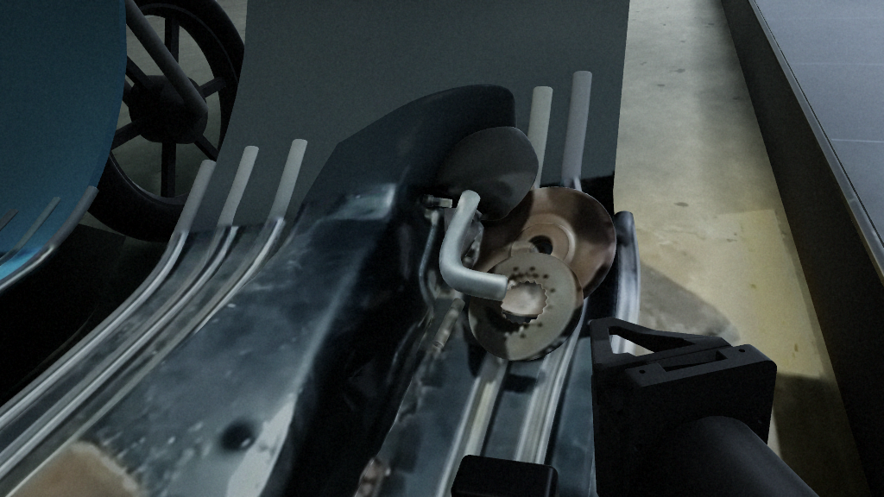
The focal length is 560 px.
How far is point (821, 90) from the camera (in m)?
1.068
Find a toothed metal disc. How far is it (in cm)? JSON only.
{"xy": [487, 322], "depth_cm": 43.6}
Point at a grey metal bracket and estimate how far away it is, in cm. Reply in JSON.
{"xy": [464, 220], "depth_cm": 41.2}
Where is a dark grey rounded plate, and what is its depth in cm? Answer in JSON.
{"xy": [492, 156], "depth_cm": 45.7}
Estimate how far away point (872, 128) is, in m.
0.914
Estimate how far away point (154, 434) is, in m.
0.308
